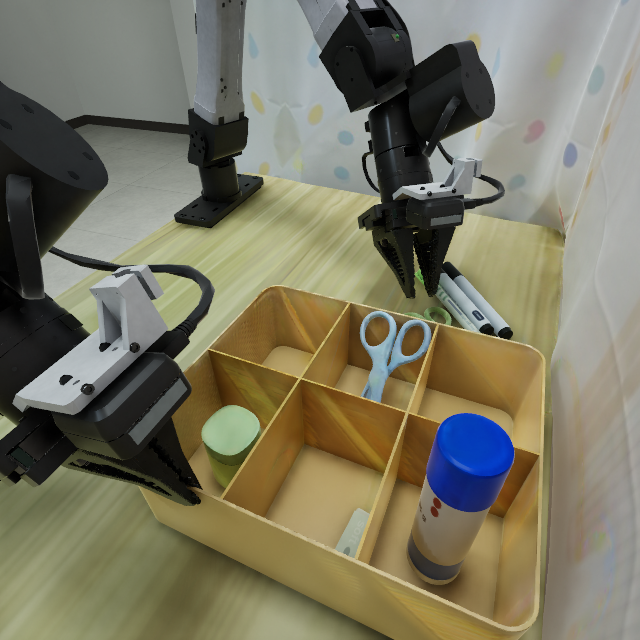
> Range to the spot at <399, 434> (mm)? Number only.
274
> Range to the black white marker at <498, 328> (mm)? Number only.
460
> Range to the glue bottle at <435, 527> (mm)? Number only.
236
